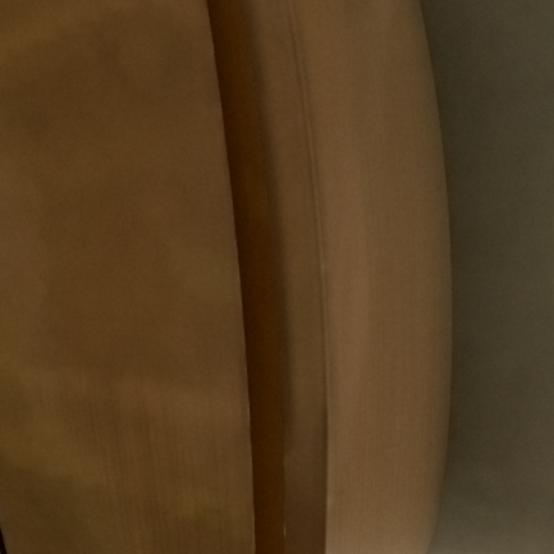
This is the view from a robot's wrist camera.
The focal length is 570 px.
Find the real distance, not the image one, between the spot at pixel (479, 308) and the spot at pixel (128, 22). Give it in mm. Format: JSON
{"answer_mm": 560}
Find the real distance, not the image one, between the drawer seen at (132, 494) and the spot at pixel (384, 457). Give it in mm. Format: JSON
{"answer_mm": 153}
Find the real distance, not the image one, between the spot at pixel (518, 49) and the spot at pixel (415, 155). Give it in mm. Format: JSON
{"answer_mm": 316}
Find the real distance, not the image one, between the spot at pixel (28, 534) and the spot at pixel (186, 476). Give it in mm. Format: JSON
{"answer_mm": 158}
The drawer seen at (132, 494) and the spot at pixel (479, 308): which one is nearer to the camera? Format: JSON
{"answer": "drawer seen at (132, 494)"}
